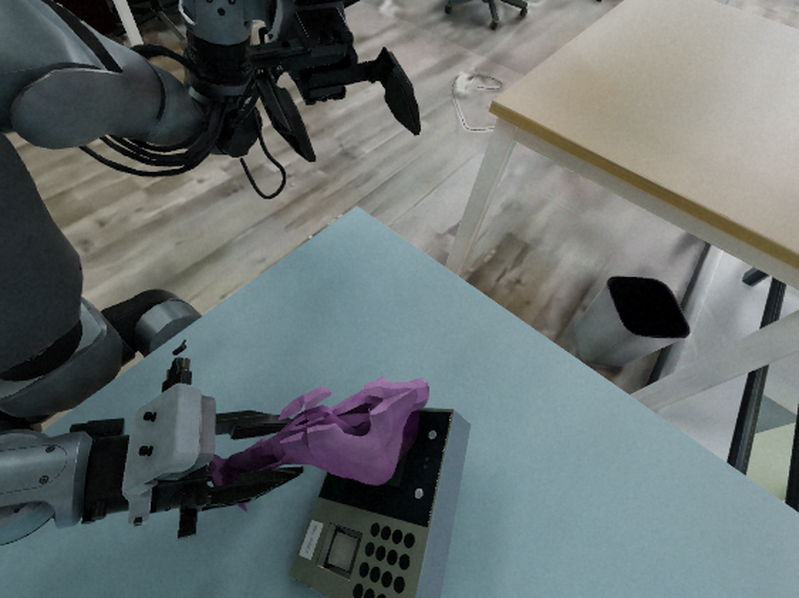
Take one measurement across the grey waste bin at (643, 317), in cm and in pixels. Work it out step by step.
Actual size ≈ 27.3 cm
Edges: (608, 278), (642, 356)
Size in the image = √((642 - 608)² + (356 - 278)²) = 85 px
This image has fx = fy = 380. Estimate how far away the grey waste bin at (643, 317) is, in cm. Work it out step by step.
Depth = focal length · actual size / size in the image = 380 · 27.3 / 85 = 122.0 cm
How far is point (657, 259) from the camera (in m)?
1.656
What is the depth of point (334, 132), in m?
1.959
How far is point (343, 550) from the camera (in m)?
0.314
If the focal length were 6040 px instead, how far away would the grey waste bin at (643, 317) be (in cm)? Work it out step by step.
Depth = focal length · actual size / size in the image = 6040 · 27.3 / 85 = 1939.9 cm
